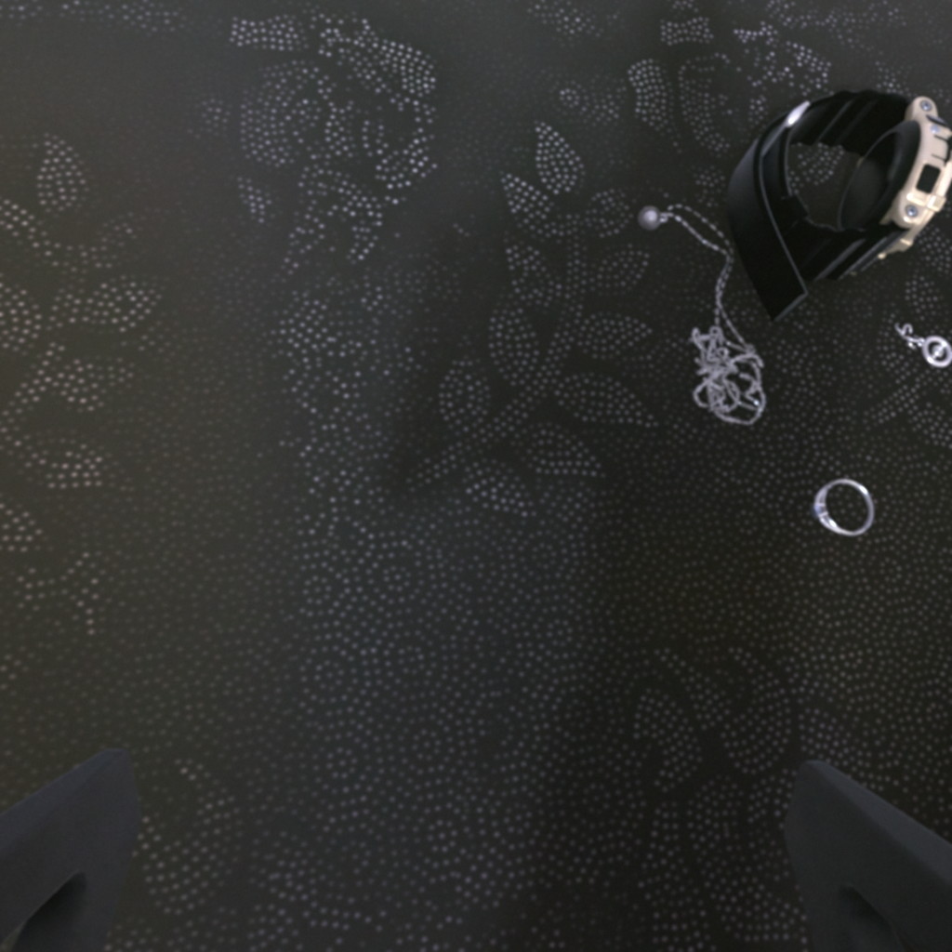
Straight-line distance, gripper fingertips to the silver ring at 816,513? 0.194 metres
Straight-line distance, gripper fingertips to the silver chain necklace at 711,365? 0.199 metres
Straight-line distance, gripper fingertips to the point at 883,212? 0.250 metres
Straight-line distance, gripper fingertips to the point at 841,95? 0.287 metres
